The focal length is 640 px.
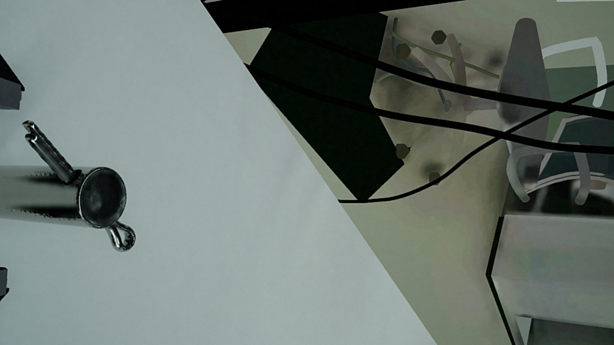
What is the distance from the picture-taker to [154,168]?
0.24 m

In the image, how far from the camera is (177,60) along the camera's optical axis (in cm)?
24.9

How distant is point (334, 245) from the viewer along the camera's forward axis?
0.36 meters

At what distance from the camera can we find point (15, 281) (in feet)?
0.63

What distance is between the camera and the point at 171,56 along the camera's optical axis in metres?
0.25

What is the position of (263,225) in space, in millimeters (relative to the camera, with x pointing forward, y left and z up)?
(300, 20, -25)

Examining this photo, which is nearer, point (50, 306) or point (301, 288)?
point (50, 306)

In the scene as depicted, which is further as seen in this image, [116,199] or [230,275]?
[230,275]

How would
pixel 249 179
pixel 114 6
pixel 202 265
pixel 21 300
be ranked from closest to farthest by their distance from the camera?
pixel 21 300, pixel 114 6, pixel 202 265, pixel 249 179

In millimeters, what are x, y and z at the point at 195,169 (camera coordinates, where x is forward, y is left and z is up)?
(259, 45, 1)

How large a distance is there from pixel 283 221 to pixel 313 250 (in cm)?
3.4

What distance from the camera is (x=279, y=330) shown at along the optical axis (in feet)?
1.03

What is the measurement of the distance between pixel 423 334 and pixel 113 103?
327mm

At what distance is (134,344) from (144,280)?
0.076ft

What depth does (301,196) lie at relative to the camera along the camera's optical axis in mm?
328

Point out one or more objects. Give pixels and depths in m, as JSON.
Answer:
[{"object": "small metal pin", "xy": [60, 168], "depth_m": 0.135}]

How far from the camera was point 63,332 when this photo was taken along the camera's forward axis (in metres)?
0.21
